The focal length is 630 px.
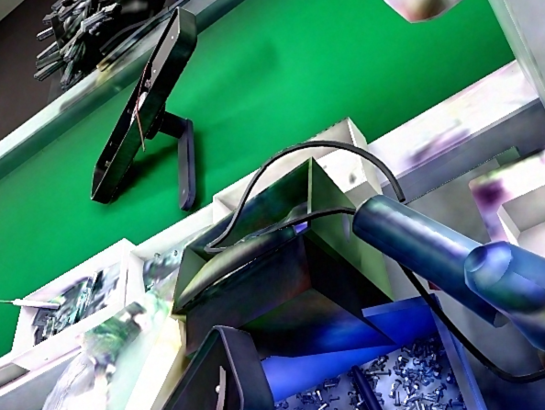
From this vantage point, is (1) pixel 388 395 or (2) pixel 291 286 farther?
(1) pixel 388 395

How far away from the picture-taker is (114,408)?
50.0 cm

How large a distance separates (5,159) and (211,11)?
0.392 metres

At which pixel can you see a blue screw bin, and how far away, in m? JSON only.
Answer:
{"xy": [291, 373], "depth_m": 0.395}

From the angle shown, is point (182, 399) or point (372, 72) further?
point (372, 72)

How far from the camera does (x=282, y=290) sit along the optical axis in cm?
33.6

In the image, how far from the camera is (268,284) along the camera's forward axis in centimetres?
34.7

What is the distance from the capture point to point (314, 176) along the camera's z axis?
39.7 cm

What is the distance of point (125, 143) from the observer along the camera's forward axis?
0.676 meters

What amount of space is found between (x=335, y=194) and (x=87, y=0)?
30.09 inches

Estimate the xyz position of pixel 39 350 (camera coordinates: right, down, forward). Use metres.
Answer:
(-0.217, 0.135, 0.586)

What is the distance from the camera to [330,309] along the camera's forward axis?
1.113ft

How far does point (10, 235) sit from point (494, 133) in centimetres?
65.4

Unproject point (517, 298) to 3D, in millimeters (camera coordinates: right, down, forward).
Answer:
(105, 40, 271)

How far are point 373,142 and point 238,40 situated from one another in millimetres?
327

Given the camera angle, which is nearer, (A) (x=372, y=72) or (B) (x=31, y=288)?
(A) (x=372, y=72)

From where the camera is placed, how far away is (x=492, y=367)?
0.322m

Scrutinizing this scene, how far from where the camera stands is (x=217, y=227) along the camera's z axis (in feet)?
1.445
